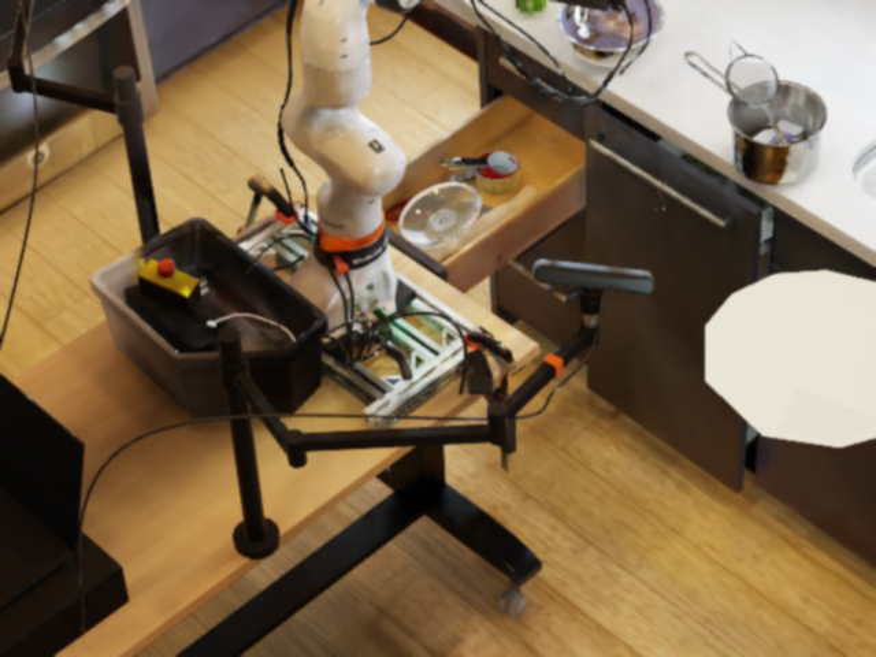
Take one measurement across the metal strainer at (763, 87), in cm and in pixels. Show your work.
Actual span ≈ 8.2 cm
Endpoints: (745, 106), (776, 74)
Apparent span = √((776 − 745)² + (106 − 74)²) = 45 px
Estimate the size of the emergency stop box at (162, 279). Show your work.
Actual span ≈ 11.1 cm
Endpoints: (141, 270), (201, 296)
Apparent span = √((201 − 141)² + (296 − 270)²) = 65 px
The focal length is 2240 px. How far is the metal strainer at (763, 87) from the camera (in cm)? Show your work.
Depth = focal length × actual span / apparent span = 2240 × 8.2 / 45 = 408.2 cm
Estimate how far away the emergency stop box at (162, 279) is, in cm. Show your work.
Depth = focal length × actual span / apparent span = 2240 × 11.1 / 65 = 382.5 cm
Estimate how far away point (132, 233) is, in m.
5.240
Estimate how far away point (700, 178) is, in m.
3.978
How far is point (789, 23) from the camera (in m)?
4.202
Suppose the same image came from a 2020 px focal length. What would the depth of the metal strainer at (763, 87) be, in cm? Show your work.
Depth = focal length × actual span / apparent span = 2020 × 8.2 / 45 = 368.1 cm
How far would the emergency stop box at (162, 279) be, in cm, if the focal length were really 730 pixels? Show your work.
Depth = focal length × actual span / apparent span = 730 × 11.1 / 65 = 124.7 cm
